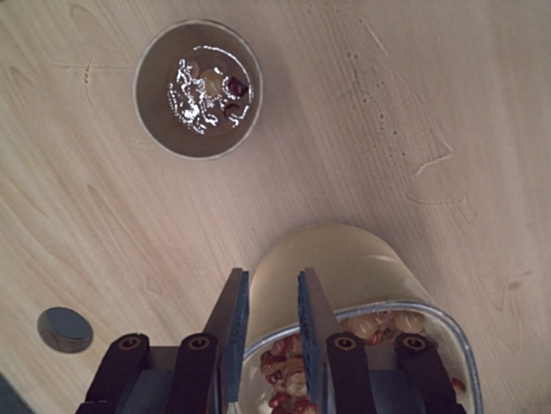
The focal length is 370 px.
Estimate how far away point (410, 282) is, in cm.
22.9
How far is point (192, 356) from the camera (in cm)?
10.2
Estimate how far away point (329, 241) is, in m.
0.281
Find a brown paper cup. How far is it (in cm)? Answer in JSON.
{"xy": [160, 86], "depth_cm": 23.3}
